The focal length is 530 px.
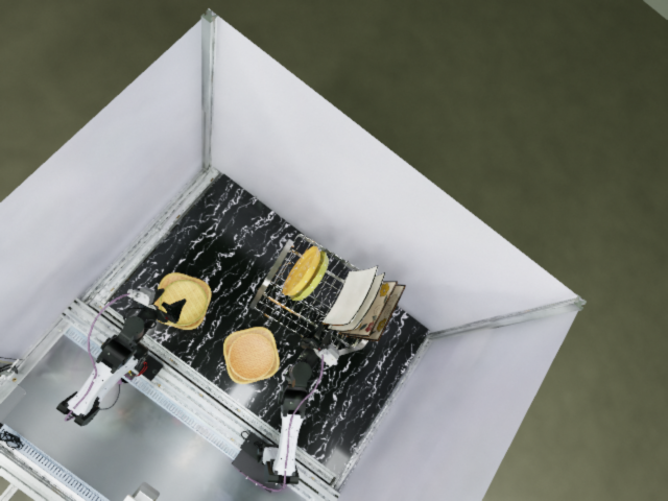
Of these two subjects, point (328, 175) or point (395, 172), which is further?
point (328, 175)

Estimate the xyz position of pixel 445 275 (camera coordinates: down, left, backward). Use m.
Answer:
(0.083, -0.376, -1.782)

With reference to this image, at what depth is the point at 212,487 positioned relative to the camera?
1921 mm

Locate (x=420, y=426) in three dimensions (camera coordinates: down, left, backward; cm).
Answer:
(60.1, -29.4, -179.7)

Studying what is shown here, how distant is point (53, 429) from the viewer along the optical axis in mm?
1850

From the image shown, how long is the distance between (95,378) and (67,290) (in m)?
0.439

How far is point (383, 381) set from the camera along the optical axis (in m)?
2.169

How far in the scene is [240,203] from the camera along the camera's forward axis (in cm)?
221.2

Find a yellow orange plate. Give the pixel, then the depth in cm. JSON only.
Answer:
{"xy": [306, 266], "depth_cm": 179.1}

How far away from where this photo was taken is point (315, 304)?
218.1 centimetres

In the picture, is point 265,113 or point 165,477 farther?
point 165,477

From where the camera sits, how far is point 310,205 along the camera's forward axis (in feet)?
6.511

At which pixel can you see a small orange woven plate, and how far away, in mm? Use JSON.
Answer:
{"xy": [246, 358], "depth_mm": 2044}

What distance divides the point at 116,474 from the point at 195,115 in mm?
1287

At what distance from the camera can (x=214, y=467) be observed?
76.39 inches

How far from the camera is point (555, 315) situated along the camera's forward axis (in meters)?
1.489

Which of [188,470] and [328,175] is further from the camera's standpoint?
[188,470]

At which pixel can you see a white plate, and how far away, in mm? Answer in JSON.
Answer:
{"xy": [354, 300], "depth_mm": 1752}

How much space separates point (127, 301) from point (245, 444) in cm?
70.2

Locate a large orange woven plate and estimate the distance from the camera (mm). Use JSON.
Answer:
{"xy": [167, 278], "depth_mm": 2043}

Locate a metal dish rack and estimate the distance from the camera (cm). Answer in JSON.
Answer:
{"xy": [267, 282], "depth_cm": 173.2}

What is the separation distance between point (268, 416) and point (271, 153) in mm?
998
